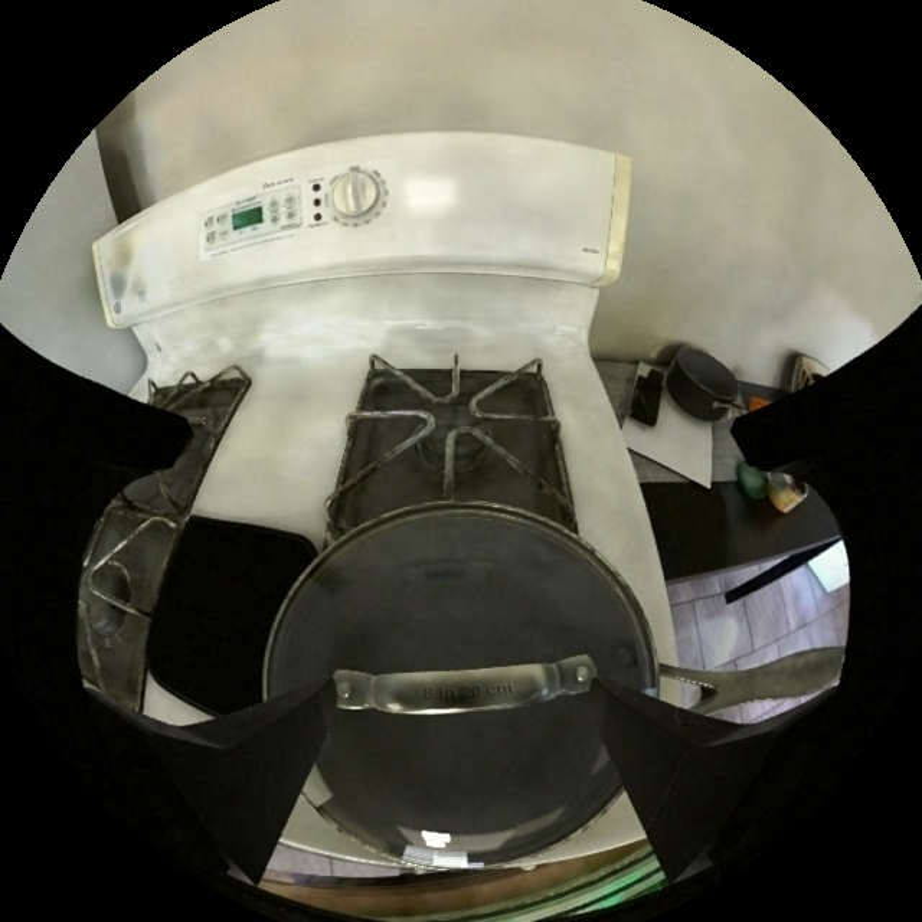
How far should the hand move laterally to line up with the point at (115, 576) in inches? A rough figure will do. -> left by 15
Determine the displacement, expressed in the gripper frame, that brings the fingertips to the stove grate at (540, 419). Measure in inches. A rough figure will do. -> right by 3; up by 5; forward by 9
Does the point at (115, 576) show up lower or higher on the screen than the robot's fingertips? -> higher
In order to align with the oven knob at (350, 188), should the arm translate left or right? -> left
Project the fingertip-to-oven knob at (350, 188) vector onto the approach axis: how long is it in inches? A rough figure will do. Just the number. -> 6
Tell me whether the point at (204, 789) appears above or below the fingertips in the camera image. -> below
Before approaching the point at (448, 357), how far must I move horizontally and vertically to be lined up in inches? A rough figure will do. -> left by 1; up by 9
